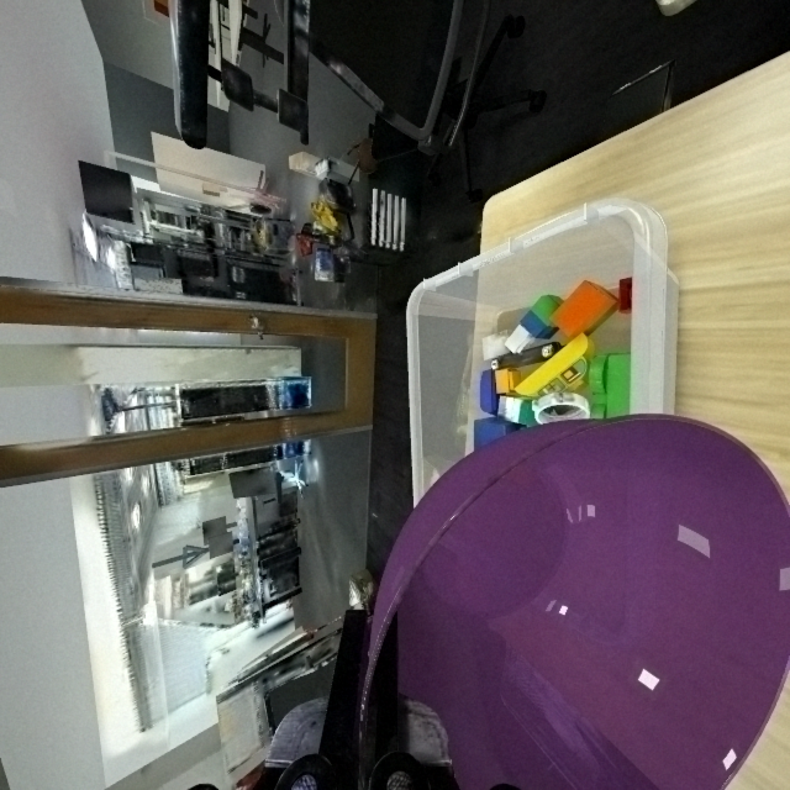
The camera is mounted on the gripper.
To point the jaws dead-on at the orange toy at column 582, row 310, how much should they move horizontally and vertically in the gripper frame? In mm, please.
199 mm right / 151 mm up

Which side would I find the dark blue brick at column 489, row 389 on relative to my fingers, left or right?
right

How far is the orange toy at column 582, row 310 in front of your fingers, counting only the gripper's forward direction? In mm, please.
about 208 mm

